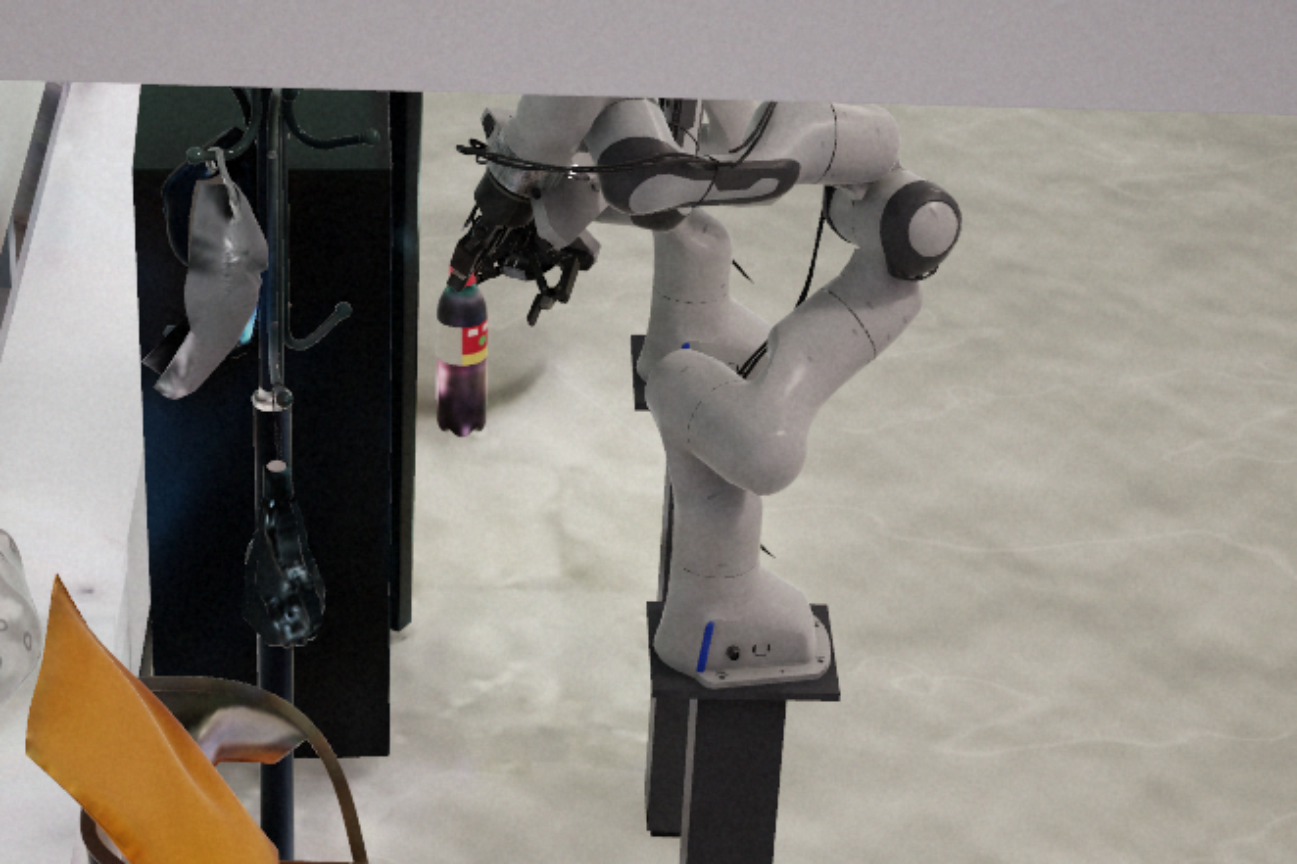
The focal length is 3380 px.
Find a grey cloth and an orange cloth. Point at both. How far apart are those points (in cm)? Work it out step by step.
Grey cloth: at (216, 226), depth ~ 416.0 cm
Orange cloth: at (173, 825), depth ~ 417.9 cm
Gap in the image plane ~ 74.2 cm
Depth gap = 417.9 - 416.0 = 1.9 cm
Straight-line distance = sqrt(gap in the image plane**2 + depth gap**2) = sqrt(74.2**2 + 1.9**2) = 74.2 cm
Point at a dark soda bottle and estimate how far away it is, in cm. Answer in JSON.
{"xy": [459, 349], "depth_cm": 409.5}
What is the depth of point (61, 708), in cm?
411.8
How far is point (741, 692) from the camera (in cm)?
421.9
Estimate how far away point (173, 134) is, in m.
4.90
